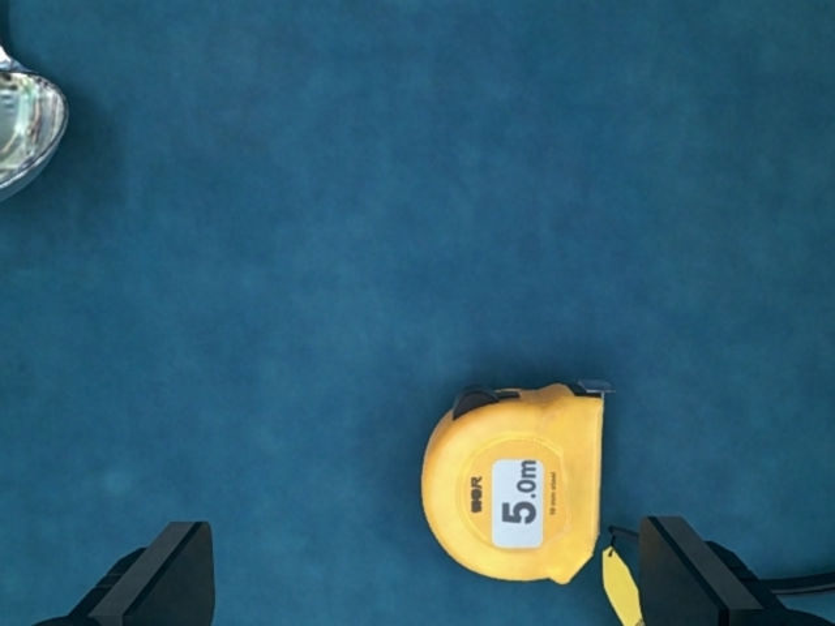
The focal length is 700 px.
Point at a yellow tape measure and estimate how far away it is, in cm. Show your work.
Position in the image: (502, 463)
Edges: (502, 578), (523, 390)
Apparent size = √((523 - 502)² + (578 - 390)²) = 189 px
Physical size ≈ 6.4 cm
Distance = focal length × physical size / apparent size = 700 × 6.4 / 189 = 23.7 cm
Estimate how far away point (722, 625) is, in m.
0.102
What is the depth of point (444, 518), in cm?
23.6
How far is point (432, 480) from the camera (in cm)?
23.6
